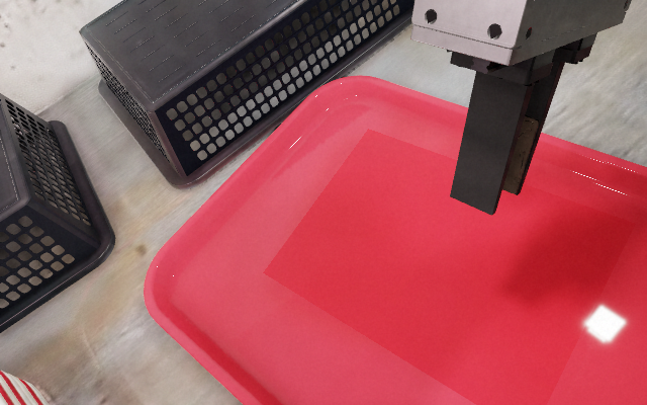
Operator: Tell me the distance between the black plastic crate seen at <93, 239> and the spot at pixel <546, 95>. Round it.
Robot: 47 cm
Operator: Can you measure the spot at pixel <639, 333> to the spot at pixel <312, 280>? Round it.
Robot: 26 cm
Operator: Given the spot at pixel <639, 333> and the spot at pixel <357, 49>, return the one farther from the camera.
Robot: the spot at pixel <357, 49>
